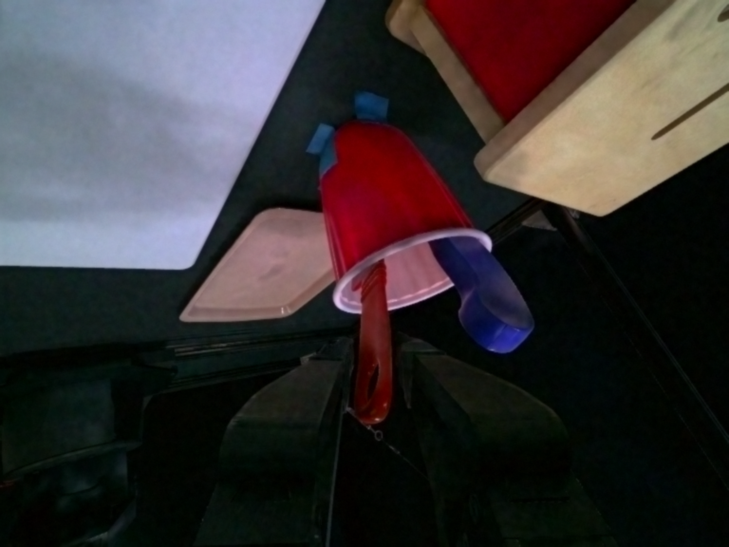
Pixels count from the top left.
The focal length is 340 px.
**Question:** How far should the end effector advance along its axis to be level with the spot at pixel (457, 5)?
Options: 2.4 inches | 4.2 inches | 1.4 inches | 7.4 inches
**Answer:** 2.4 inches

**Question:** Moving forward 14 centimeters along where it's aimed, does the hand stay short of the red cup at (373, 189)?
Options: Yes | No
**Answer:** No

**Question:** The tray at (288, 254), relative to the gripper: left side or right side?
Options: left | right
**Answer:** left

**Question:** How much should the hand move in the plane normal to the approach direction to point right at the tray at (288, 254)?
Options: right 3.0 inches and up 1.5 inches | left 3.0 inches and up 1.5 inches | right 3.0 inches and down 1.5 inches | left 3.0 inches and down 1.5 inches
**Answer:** left 3.0 inches and down 1.5 inches

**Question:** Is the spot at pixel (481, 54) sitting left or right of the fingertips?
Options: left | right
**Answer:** right

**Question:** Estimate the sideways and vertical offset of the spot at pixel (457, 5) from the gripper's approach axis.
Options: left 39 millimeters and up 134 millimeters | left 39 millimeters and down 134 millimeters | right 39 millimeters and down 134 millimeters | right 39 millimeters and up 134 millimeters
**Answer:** right 39 millimeters and up 134 millimeters

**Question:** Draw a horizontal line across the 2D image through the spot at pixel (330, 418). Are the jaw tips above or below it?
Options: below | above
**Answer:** above

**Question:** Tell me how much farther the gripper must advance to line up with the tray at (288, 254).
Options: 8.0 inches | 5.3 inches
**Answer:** 8.0 inches

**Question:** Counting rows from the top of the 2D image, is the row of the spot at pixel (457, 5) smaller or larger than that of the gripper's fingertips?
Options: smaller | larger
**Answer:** smaller

